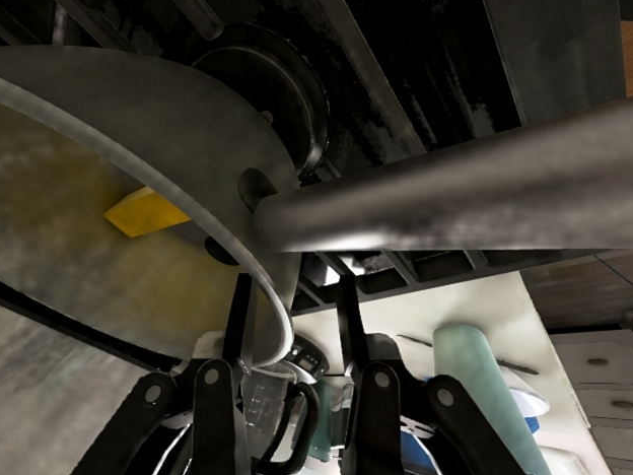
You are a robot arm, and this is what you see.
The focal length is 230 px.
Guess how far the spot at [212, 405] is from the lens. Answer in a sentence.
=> Seen from the camera, the spot at [212, 405] lies at a depth of 70 millimeters.
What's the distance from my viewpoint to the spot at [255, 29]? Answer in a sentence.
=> The spot at [255, 29] has a depth from the camera of 150 millimeters.
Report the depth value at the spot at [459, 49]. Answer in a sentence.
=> From where the picture was taken, the spot at [459, 49] is about 131 millimeters away.
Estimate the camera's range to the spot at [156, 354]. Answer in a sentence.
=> The range from the camera to the spot at [156, 354] is 385 millimeters.
